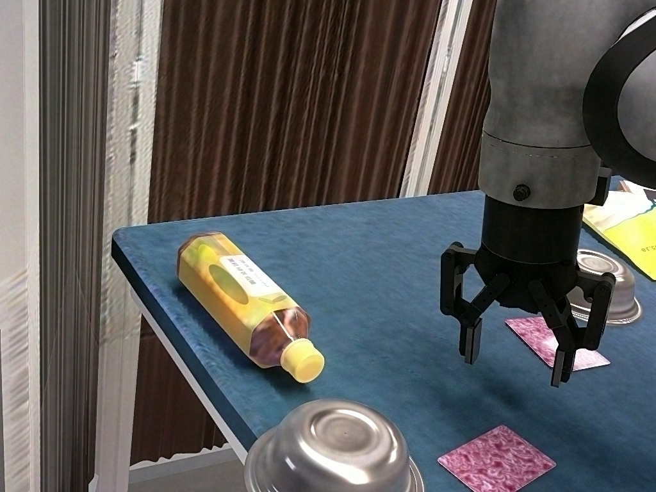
1. What is the depth value of the point at <599, 411>?
around 700 millimetres
2. distance camera the yellow drink bottle @ <220, 262>
around 712 millimetres
3. Can you tell me which is farther away, the pink playing card @ <521, 466> or the point at <286, 220>?
the point at <286, 220>
4. How far away from the viewer does the point at <152, 229> sit?
around 883 millimetres
5. At what distance from the camera does the point at <142, 464> appear?
around 1380 millimetres
6. Seen from the camera, which is farther off, the point at <595, 134> or the point at <314, 432>?
the point at <314, 432>
